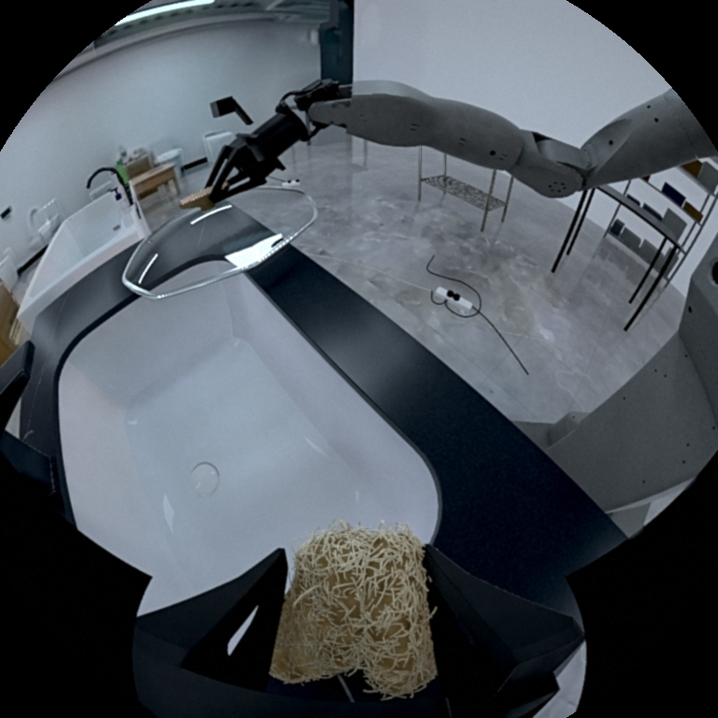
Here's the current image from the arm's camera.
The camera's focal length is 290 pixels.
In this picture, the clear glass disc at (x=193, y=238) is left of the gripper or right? left
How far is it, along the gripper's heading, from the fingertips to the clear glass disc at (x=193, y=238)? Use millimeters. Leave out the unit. 212
